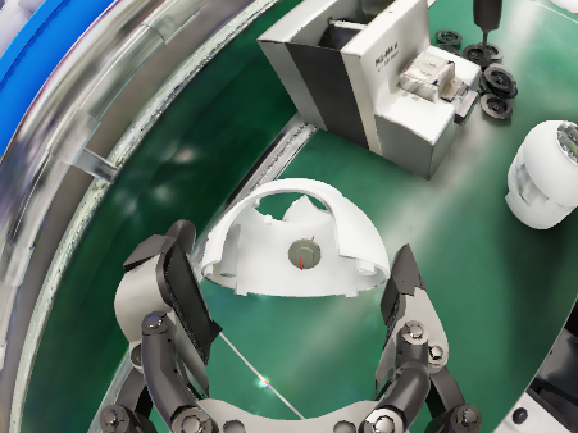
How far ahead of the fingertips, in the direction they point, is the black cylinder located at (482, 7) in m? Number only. 0.153
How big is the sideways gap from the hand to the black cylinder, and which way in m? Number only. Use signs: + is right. 0.161
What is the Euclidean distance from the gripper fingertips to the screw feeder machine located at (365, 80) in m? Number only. 0.151
